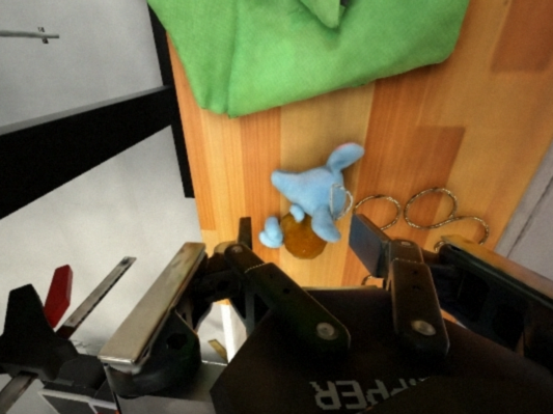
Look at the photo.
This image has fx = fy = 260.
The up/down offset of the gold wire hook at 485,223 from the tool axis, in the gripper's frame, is 0.4 inches down.
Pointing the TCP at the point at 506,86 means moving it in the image up.
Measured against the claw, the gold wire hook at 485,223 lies right.
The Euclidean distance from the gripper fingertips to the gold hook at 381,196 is 3.1 inches.
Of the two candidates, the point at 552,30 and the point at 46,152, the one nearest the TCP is the point at 552,30.
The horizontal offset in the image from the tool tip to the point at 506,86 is 4.8 inches right.
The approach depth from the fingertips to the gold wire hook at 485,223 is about 1.0 inches.
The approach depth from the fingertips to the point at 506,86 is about 0.7 inches.
